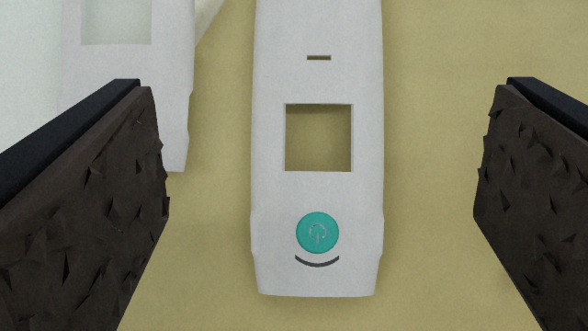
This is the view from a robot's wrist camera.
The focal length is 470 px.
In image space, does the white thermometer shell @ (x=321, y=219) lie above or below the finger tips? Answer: below
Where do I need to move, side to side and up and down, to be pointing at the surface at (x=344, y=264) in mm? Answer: 9mm right; 50mm down
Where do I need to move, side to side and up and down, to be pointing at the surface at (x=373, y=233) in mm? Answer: 18mm right; 43mm down
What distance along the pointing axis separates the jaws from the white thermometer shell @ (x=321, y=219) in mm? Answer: 39mm
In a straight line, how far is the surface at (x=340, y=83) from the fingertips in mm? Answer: 59mm
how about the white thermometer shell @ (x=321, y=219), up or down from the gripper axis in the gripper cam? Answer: down
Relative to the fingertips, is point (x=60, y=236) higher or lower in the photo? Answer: lower
